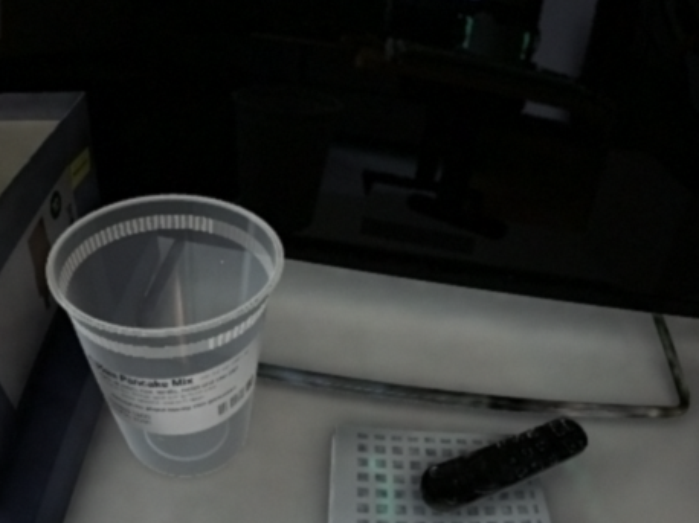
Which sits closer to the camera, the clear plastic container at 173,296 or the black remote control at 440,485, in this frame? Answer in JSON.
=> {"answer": "black remote control"}
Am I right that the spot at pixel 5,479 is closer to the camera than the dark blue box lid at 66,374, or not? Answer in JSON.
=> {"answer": true}
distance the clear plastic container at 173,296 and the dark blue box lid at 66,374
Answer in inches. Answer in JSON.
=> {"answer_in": 3.4}
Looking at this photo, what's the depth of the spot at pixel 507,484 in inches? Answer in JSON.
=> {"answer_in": 10.1}
